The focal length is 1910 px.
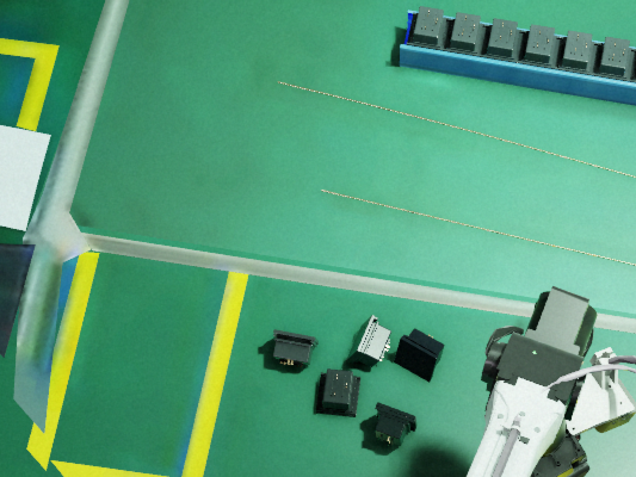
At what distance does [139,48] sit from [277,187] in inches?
9.74

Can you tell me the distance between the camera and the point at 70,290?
2104 millimetres

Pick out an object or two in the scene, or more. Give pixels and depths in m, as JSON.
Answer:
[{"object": "black block", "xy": [396, 420], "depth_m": 1.985}]

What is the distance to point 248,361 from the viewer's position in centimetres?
206.3

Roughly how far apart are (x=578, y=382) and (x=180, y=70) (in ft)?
2.502

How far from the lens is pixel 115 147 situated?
7.157 ft

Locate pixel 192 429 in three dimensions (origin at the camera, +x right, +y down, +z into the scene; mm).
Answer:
(-133, 203, 2030)

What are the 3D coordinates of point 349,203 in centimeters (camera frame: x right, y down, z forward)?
(3.5, -3.9, 214.3)

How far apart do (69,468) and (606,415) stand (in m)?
0.579

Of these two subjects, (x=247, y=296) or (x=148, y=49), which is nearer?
(x=247, y=296)

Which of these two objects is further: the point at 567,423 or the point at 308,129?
the point at 308,129

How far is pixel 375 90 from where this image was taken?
2.206 m

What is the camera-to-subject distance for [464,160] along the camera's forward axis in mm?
2164

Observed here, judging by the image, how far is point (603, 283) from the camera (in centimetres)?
209.3

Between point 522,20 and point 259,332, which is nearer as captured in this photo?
point 259,332

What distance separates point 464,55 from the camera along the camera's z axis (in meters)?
2.173

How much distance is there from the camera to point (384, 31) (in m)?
2.240

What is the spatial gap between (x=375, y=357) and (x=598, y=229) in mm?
299
